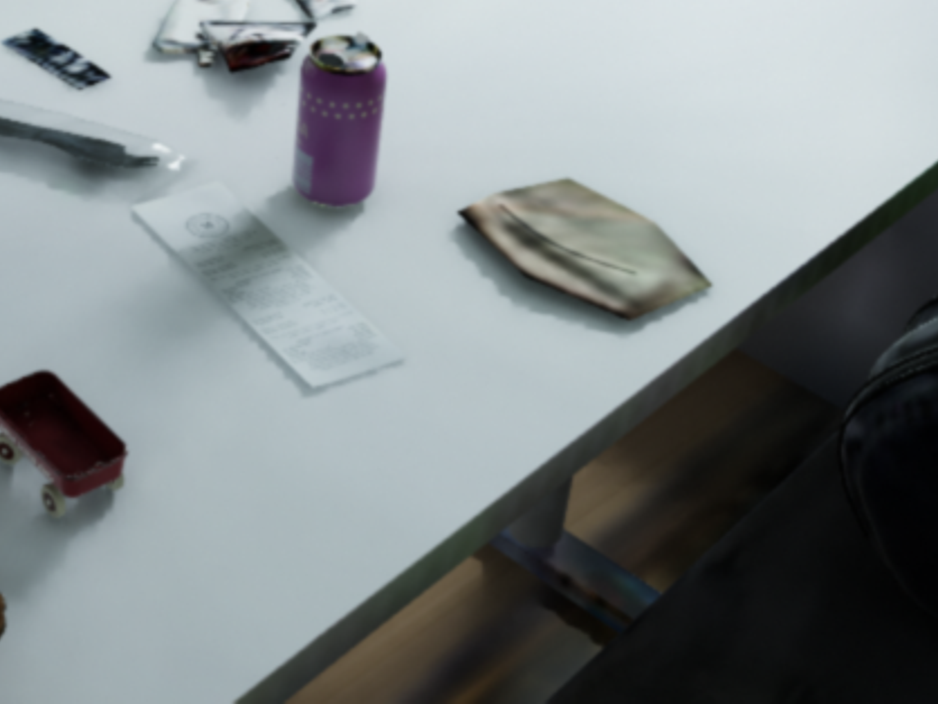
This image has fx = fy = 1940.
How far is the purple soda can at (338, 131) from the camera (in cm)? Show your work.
Physical span ~ 13.0 cm
Endpoints: (333, 206), (346, 36)
Apparent span = sqrt((346 - 333)**2 + (206 - 36)**2) = 170 px
Depth = focal length * physical span / apparent span = 1940 * 13.0 / 170 = 148.4 cm
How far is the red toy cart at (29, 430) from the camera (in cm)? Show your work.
Physical span ~ 6.2 cm
Endpoints: (1, 459), (70, 390)
Apparent span = sqrt((70 - 1)**2 + (459 - 390)**2) = 98 px
Depth = focal length * physical span / apparent span = 1940 * 6.2 / 98 = 122.7 cm
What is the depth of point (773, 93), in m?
1.68
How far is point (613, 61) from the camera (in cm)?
171.3
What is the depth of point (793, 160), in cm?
158.6
